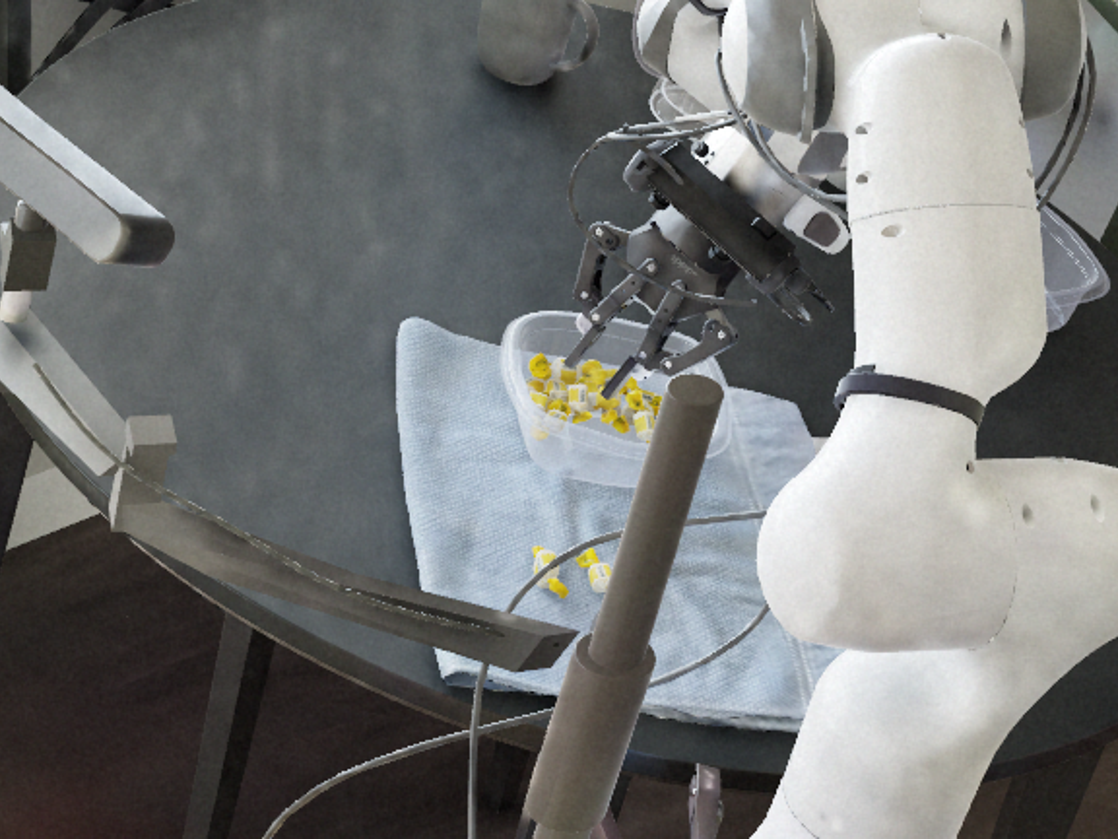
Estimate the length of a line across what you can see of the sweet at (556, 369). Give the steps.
Physical size ≈ 6.0 cm
Edge pixels: (530, 366), (605, 375)
Apparent size = √((605 - 530)² + (375 - 366)²) = 76 px
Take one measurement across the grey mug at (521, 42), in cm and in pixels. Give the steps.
Physical size ≈ 10.9 cm
Edge pixels: (477, 42), (597, 42)
Apparent size = 597 - 477 = 120 px
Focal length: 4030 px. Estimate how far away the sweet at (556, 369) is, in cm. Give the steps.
Depth = focal length × physical size / apparent size = 4030 × 6.0 / 76 = 318.2 cm
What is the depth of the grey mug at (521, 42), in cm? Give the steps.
Depth = focal length × physical size / apparent size = 4030 × 10.9 / 120 = 366.1 cm
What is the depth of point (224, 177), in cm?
323.3
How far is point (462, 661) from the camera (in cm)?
276.2
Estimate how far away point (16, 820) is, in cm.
366.3
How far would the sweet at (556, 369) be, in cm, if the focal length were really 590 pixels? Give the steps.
Depth = focal length × physical size / apparent size = 590 × 6.0 / 76 = 46.6 cm
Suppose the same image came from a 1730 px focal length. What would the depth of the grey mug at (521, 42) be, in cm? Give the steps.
Depth = focal length × physical size / apparent size = 1730 × 10.9 / 120 = 157.1 cm
